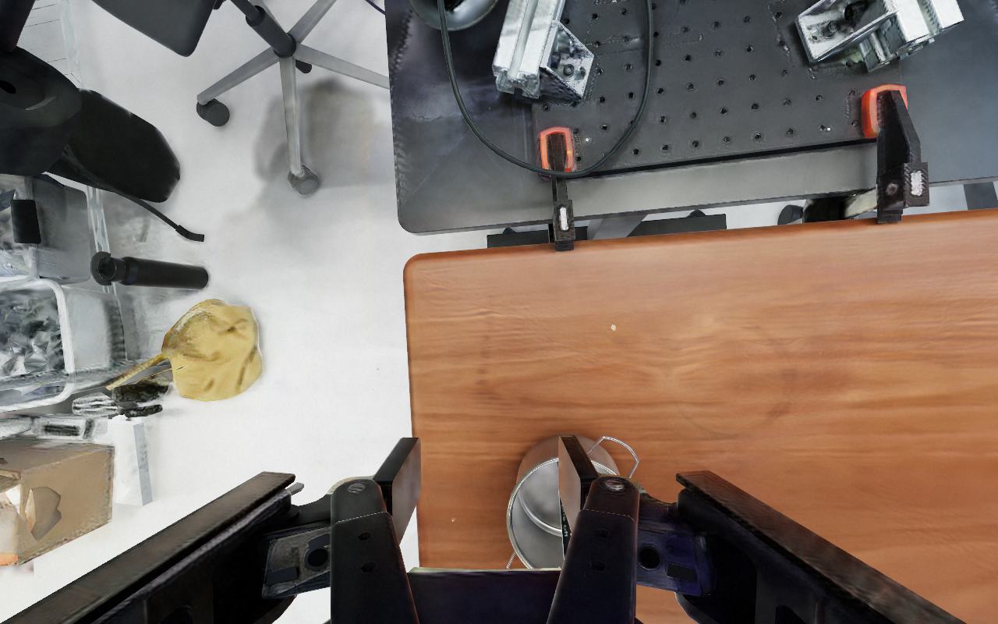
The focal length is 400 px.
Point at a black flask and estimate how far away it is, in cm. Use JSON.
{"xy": [166, 277], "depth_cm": 114.7}
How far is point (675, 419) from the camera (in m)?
0.35
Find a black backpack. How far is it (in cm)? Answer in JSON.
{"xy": [117, 150], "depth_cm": 108.5}
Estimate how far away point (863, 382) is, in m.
0.33
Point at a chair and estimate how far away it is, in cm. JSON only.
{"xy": [260, 15], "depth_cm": 99.0}
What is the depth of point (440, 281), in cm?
37.6
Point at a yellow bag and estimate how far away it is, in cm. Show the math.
Position in the image: (218, 370)
Edge pixels: (166, 334), (224, 399)
Apparent span = sqrt((224 - 166)^2 + (399 - 334)^2) = 87 px
Real span: about 24.0 cm
Depth = focal length * real span / apparent span = 400 * 24.0 / 87 = 110.3 cm
